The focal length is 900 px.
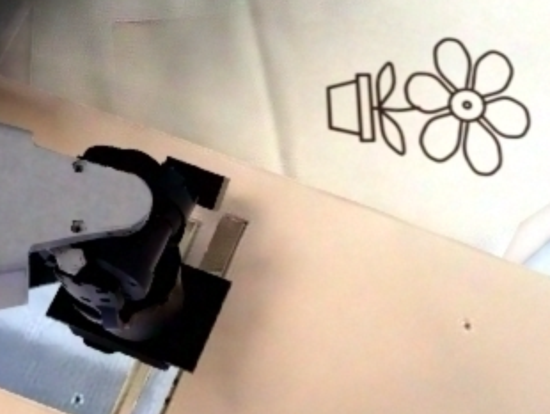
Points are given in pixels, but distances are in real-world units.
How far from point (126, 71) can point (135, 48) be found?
0.025 meters

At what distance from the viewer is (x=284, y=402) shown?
65.9 cm

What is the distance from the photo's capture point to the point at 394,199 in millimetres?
779

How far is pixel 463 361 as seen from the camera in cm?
67.4

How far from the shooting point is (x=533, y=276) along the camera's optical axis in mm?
703

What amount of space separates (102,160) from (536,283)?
0.389 meters

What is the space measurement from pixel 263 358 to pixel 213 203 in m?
0.135

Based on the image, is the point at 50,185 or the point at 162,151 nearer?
the point at 50,185

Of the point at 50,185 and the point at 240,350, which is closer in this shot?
the point at 50,185

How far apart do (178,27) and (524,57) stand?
32.0cm

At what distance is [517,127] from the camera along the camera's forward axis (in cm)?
80.8

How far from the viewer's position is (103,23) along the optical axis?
840 millimetres

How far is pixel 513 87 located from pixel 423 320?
0.260 meters

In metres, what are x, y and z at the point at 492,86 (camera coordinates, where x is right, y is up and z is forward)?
(0.198, 0.110, 0.823)

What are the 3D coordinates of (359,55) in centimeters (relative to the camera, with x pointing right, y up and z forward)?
(7.7, 13.8, 83.2)

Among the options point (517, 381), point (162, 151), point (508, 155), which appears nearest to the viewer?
point (517, 381)

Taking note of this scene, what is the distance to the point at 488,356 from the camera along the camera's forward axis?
67.6cm

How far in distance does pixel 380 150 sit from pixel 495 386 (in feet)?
0.777

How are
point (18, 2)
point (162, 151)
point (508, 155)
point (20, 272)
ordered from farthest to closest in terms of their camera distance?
point (18, 2)
point (508, 155)
point (162, 151)
point (20, 272)

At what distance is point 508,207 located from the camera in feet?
2.555

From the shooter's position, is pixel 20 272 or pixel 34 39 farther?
pixel 34 39

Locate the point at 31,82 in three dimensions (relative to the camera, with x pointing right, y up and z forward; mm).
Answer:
(-217, 110, 815)

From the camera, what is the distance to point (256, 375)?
0.666 meters
